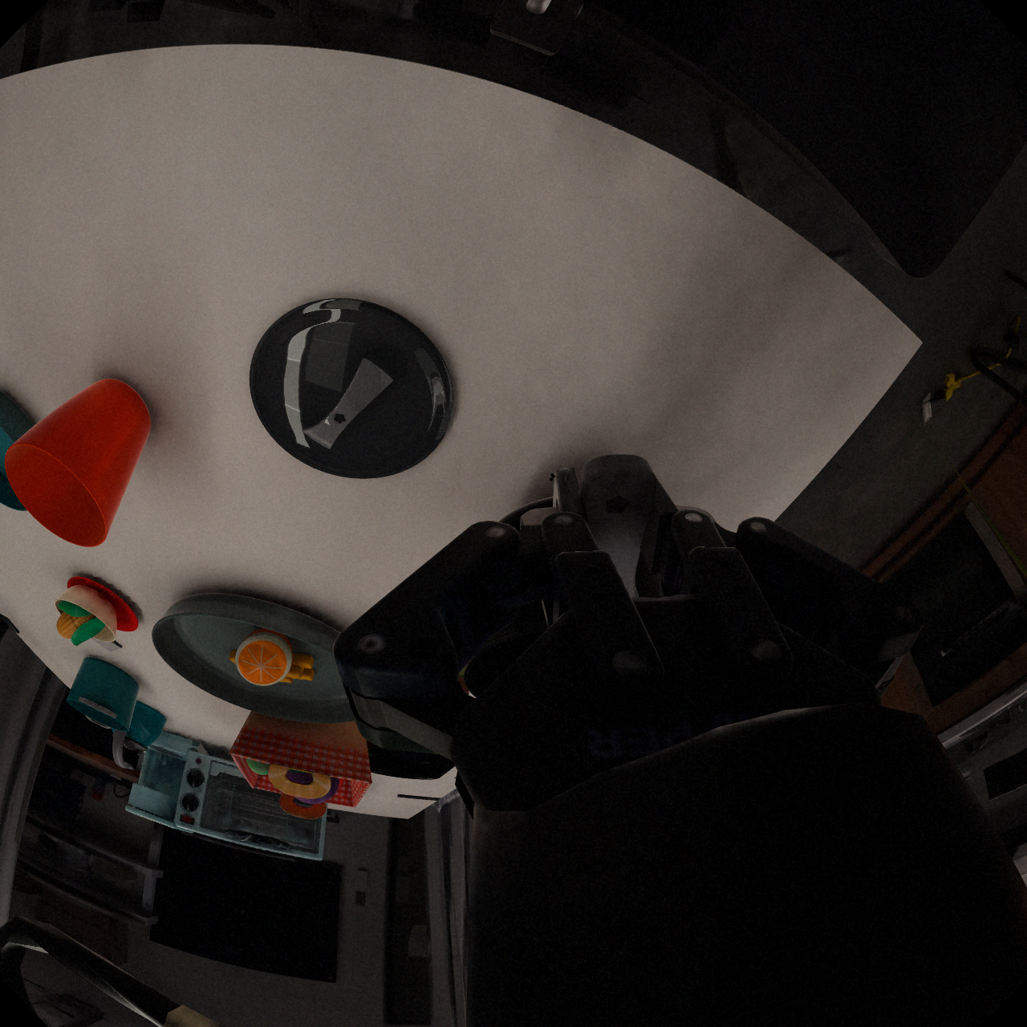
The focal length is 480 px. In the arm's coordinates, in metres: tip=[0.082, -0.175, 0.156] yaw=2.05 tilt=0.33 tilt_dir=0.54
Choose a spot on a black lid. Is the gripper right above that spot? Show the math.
Black lid: pixel (376, 364)
Where the gripper would land: (571, 372)
Error right in the image ~ -0.094 m
Error up in the image ~ 0.015 m
Image right, in the arm's axes = (cos(yaw), sin(yaw)) = (cos(2.05), sin(2.05)) = (-0.461, 0.887)
Image up, in the arm's axes = (-sin(yaw), cos(yaw)) = (-0.887, -0.461)
Move = error right * image right + error up * image up = -0.094 * (-0.461, 0.887) + 0.015 * (-0.887, -0.461) = (0.030, -0.090) m
New position = tip + move = (0.082, -0.175) + (0.030, -0.090) = (0.112, -0.265) m
Distance to move = sqrt(0.030**2 + (-0.090)**2) = 0.095 m
Lined up (within 0.02 m)? 0.095 >= 0.02, so no
